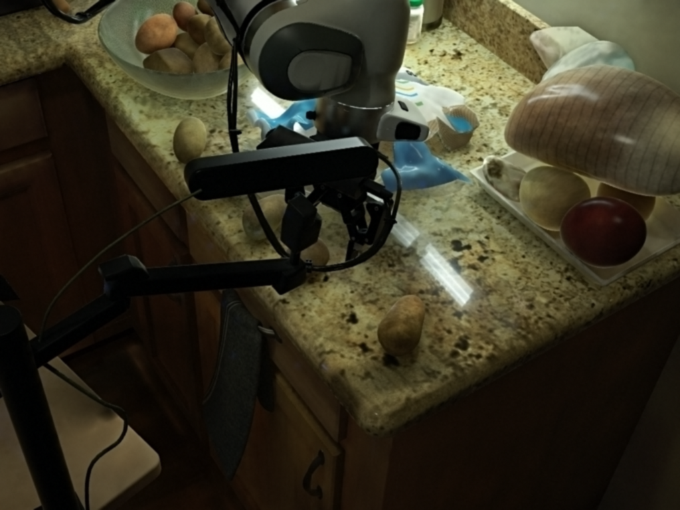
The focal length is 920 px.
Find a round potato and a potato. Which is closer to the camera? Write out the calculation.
Round potato: at (156, 30), depth ≈ 148.6 cm
Potato: at (403, 317), depth ≈ 111.3 cm
Comparison: 111.3 < 148.6
Answer: potato
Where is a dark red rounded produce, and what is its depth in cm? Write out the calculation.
Position in the image: (584, 230)
Edge pixels: (576, 203), (631, 258)
Size in pixels = √((631 − 576)² + (258 − 203)²) = 78 px
Real size ≈ 10.0 cm
Distance from the camera = focal length × real size ÷ size in pixels = 920 × 10.0 ÷ 78 = 117.9 cm
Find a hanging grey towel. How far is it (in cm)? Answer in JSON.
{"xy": [240, 386], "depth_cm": 135.4}
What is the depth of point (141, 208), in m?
1.640
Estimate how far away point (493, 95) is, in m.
1.530
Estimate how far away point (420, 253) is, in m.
1.255
